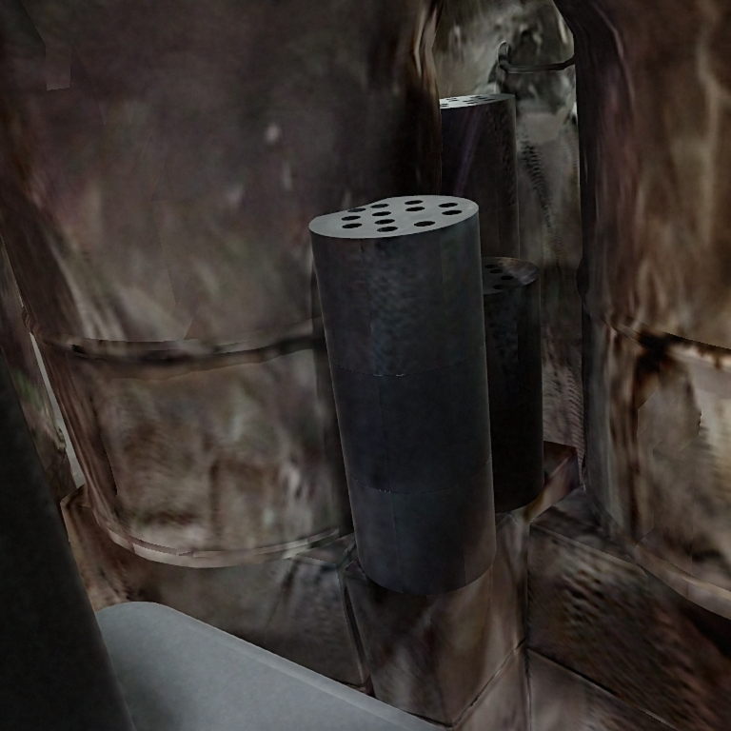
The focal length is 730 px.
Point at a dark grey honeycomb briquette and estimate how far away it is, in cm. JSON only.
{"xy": [406, 308], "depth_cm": 44.1}
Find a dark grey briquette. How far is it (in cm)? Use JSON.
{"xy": [464, 546], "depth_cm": 52.3}
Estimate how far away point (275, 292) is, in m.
0.501
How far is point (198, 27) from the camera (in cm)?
41.7
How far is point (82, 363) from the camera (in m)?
0.542
